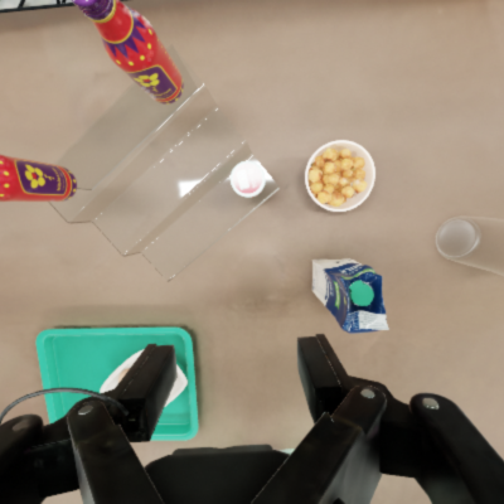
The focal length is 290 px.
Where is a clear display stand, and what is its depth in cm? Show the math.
Position in the image: (149, 206)
Endpoints: (102, 113), (212, 244)
Size in the image = √((212 − 102)² + (244 − 113)²) = 171 px
Physical size ≈ 26.9 cm
Distance = focal length × physical size ÷ size in the image = 290 × 26.9 ÷ 171 = 45.6 cm
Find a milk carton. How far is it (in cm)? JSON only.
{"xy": [359, 311], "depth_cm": 39.6}
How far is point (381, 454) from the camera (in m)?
0.095
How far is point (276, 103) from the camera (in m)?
0.530
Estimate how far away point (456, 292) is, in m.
0.575
